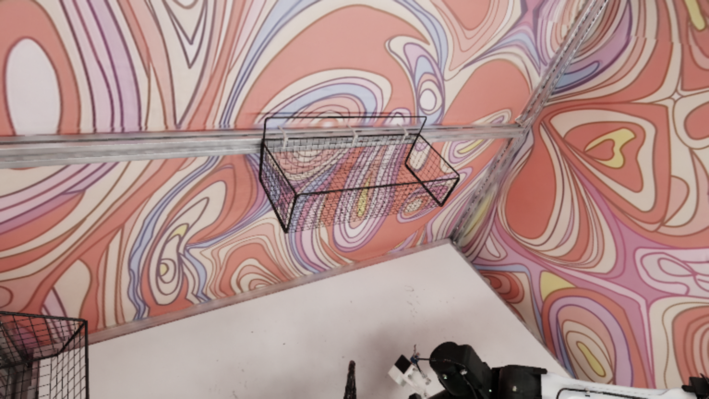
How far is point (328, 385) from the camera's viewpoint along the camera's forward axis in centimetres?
77.1

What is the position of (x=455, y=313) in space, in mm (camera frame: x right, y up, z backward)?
(286, -323, -1012)

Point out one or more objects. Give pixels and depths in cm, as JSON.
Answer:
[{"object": "black wire basket", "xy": [327, 191], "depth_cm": 54.3}]

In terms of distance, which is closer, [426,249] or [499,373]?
[499,373]

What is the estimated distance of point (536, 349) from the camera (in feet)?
3.241

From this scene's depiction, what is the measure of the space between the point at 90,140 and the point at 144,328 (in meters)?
0.466

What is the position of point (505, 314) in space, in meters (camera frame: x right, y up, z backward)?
(0.447, -0.340, -1.057)

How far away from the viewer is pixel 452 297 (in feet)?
3.460

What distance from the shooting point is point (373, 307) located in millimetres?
957

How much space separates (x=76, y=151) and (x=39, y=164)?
0.150ft

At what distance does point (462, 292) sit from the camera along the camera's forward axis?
1.082 metres

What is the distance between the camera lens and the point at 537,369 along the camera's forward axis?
554 millimetres

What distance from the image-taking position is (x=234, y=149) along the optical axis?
59.6 cm

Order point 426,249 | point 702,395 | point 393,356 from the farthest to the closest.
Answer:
1. point 426,249
2. point 393,356
3. point 702,395

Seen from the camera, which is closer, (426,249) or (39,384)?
(39,384)

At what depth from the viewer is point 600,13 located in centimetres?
83.7

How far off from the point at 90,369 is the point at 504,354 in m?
0.943

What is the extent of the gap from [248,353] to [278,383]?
0.093 metres
